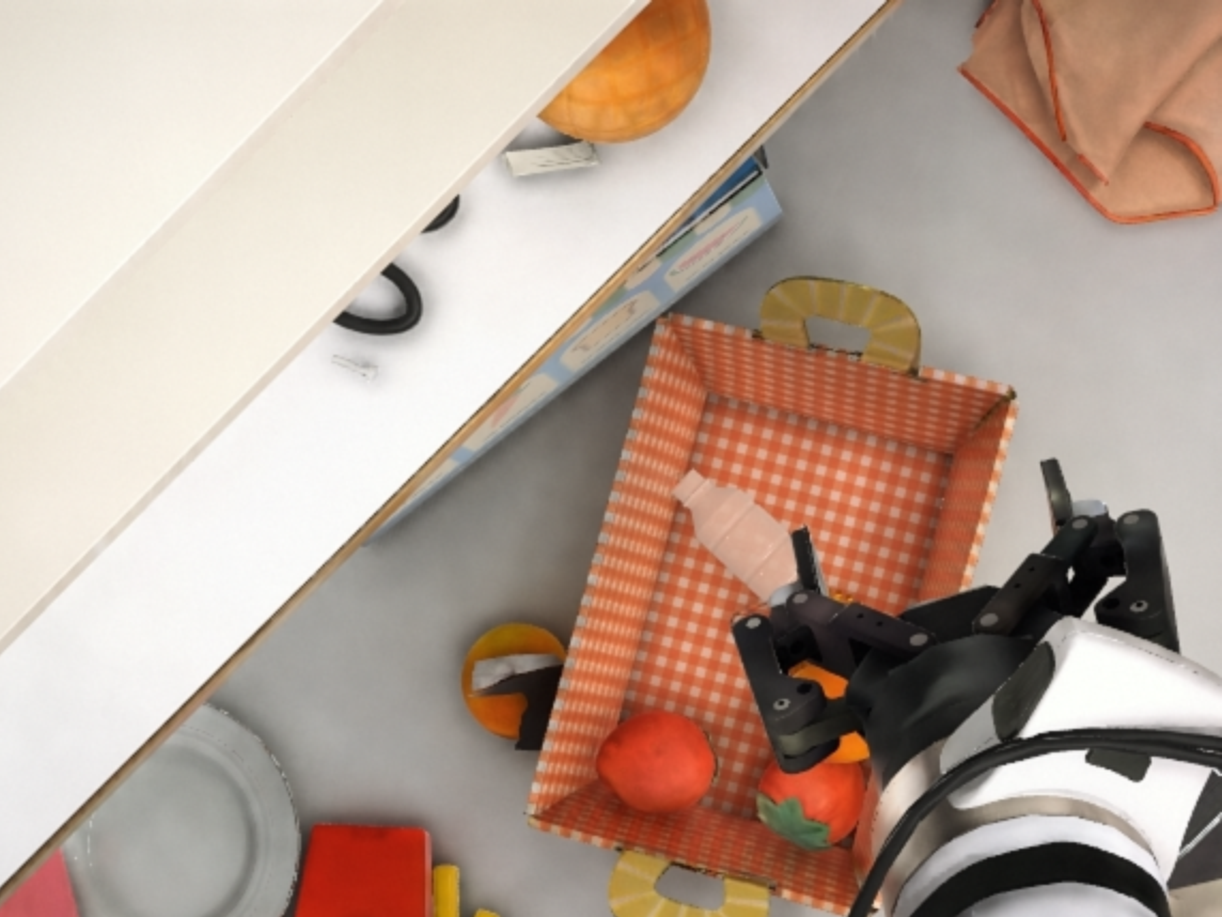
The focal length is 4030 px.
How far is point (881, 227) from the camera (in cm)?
208.9
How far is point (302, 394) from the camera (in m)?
1.607
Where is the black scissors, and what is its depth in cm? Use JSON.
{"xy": [404, 283], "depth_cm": 159.2}
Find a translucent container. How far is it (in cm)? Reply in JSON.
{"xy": [742, 535], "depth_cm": 205.2}
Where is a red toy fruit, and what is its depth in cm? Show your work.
Position in the image: (648, 762)
Edge pixels: (596, 763), (717, 763)
Apparent size = 717 - 596 = 121 px
Actual size ≈ 6.1 cm
Distance = focal length · actual size / apparent size = 4030 · 6.1 / 121 = 203.2 cm
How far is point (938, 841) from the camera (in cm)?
125.5
